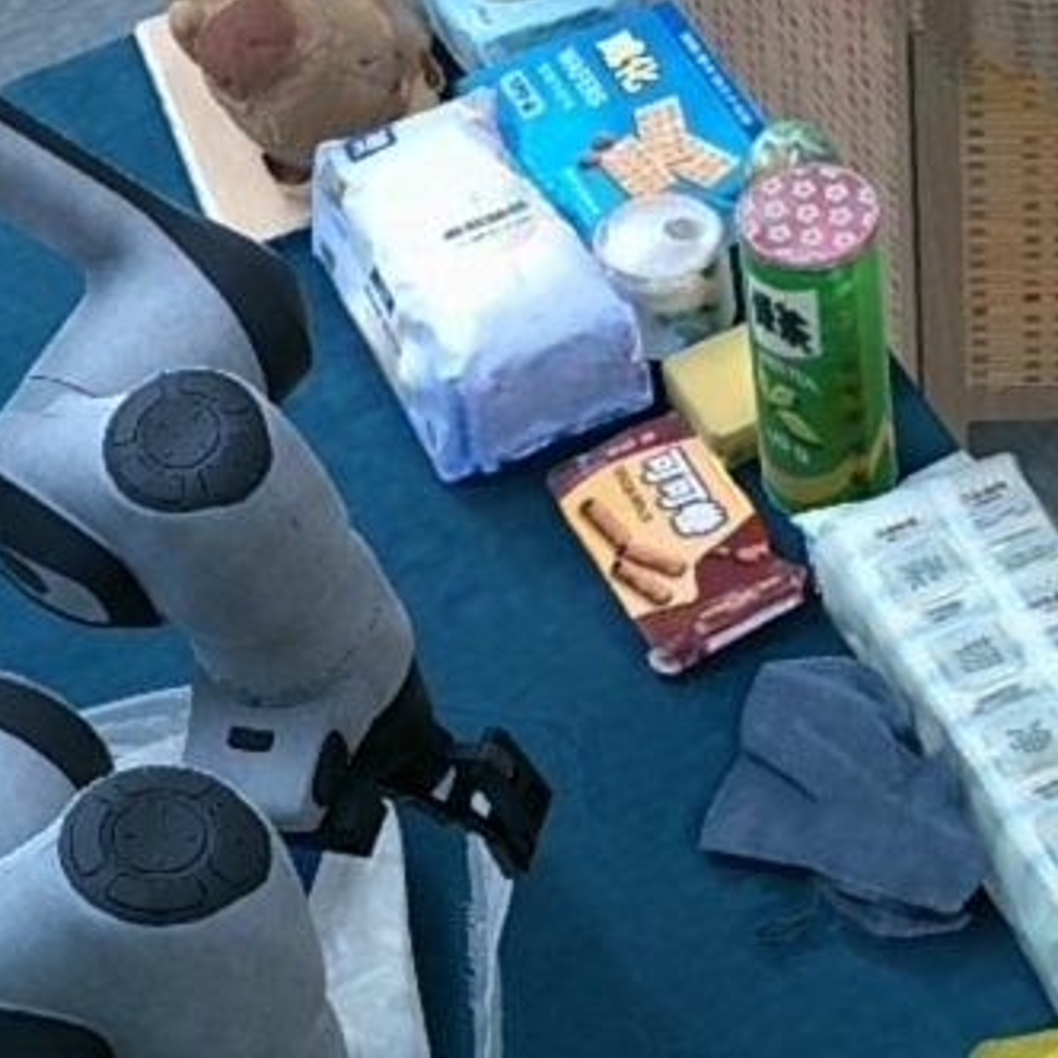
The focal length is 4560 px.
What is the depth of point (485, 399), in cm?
247.1
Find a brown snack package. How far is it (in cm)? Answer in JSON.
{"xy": [664, 572], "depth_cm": 240.1}
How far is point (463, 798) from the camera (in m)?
2.051
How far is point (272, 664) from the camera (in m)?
1.932
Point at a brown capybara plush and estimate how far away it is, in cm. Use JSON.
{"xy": [326, 1], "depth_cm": 263.2}
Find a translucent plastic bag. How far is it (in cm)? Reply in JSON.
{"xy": [489, 884], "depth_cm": 220.8}
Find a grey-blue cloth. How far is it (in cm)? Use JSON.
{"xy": [842, 820], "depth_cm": 227.3}
